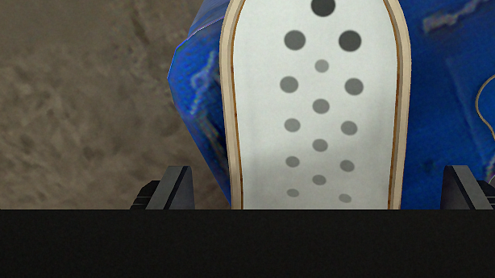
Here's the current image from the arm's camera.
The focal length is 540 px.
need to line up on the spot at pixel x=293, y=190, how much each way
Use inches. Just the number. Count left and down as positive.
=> [0.4, 0.5]
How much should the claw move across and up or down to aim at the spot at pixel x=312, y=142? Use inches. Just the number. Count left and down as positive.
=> [0.1, -0.4]
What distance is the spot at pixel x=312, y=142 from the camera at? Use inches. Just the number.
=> 7.6
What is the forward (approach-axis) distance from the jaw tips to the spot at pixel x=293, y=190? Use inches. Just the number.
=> 0.6
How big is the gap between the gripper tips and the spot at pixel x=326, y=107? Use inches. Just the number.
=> 1.0
